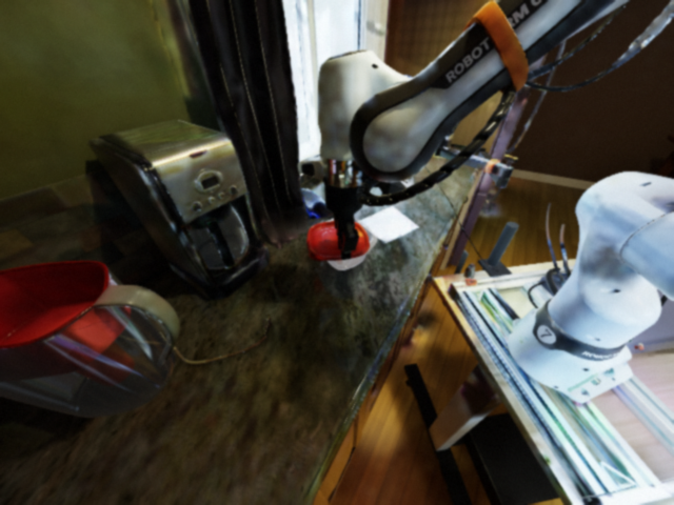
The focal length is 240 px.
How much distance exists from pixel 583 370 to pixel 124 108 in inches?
41.67

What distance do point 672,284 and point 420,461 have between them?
116.8cm

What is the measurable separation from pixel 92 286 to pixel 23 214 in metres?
0.24

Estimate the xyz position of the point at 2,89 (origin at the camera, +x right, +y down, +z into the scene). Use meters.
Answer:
(-0.547, -0.266, 0.388)

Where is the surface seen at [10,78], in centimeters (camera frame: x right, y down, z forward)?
(-53.8, -28.7, 39.0)

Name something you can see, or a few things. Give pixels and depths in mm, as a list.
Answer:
- white paper sheet (394,226): 813 mm
- power cord (175,349): 495 mm
- clear container (112,340): 329 mm

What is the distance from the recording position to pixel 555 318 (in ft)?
1.44

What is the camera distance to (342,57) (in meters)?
0.30

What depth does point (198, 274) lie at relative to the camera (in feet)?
1.87

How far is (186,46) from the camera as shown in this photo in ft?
1.87

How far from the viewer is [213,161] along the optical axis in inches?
18.37

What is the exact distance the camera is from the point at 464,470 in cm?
101.6

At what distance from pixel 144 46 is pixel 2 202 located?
407mm

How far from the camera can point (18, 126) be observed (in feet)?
1.35

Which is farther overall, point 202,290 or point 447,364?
point 447,364

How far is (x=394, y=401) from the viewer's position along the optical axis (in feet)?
4.01

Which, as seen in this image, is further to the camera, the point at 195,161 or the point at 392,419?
the point at 392,419

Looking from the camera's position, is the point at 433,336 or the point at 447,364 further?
the point at 433,336
